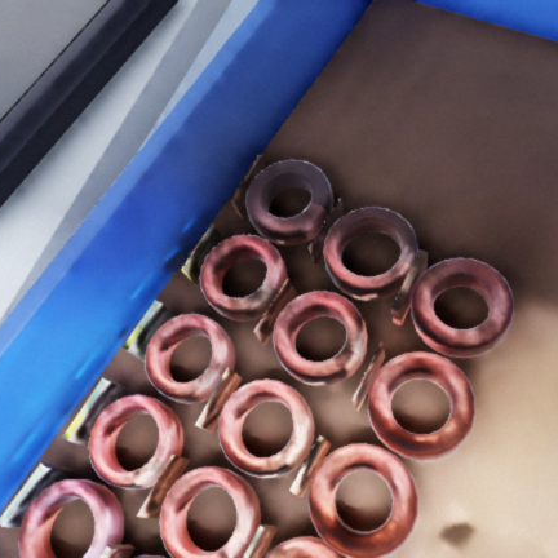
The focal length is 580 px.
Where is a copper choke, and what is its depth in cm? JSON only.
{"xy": [249, 308], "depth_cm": 23.7}
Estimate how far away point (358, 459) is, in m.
0.204
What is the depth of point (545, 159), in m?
0.251
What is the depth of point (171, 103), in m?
0.321
